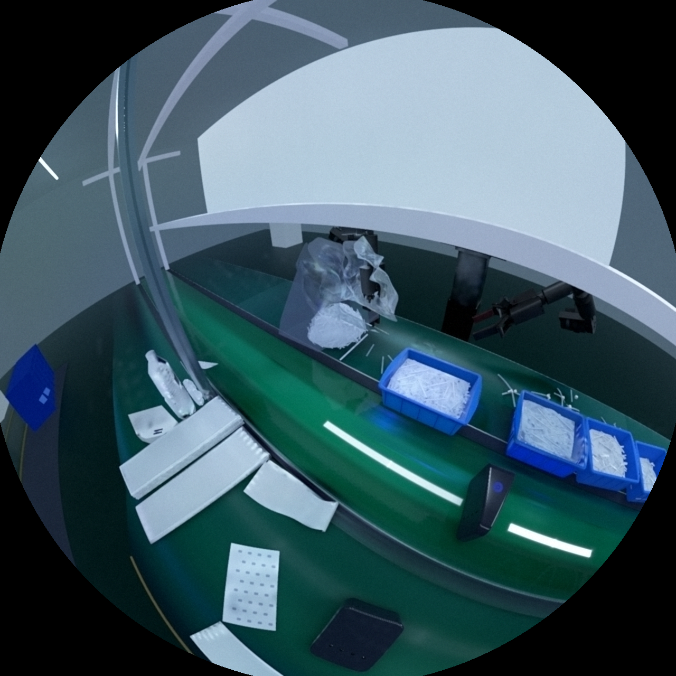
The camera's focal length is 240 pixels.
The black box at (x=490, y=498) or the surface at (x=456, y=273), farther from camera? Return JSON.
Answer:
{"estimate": "surface at (x=456, y=273)"}
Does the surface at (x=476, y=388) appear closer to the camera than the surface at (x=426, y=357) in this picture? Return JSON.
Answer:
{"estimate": true}
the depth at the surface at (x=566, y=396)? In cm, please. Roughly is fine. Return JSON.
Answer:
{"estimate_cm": 54}
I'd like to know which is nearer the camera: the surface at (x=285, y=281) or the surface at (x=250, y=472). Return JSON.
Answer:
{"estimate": "surface at (x=250, y=472)"}
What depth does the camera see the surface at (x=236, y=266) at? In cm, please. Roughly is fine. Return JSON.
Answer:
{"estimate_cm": 168}
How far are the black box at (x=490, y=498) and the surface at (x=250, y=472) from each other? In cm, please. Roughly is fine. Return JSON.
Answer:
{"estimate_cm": 49}
